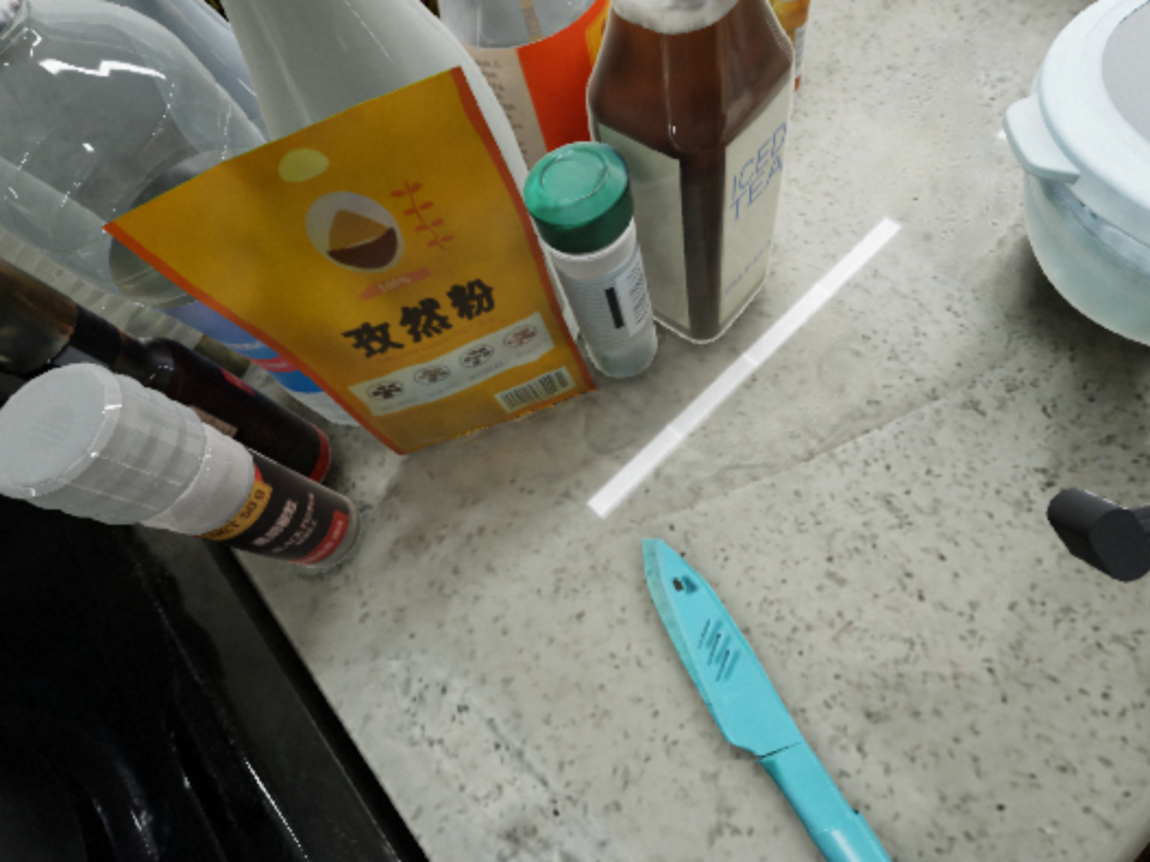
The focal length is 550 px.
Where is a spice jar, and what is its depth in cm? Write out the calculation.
Pixel: (282, 508)
Edge pixels: (239, 550), (284, 466)
Span in pixels = sqrt((284 - 239)^2 + (550 - 466)^2) = 95 px
True span ≈ 4.2 cm
Depth = focal length * true span / span in pixels = 550 * 4.2 / 95 = 24.3 cm
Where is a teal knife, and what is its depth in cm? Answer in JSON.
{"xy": [813, 784], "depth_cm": 22.2}
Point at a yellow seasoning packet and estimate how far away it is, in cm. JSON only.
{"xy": [303, 240], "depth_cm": 18.5}
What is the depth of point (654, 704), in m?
0.251
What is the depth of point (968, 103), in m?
0.328
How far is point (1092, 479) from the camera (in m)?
0.251
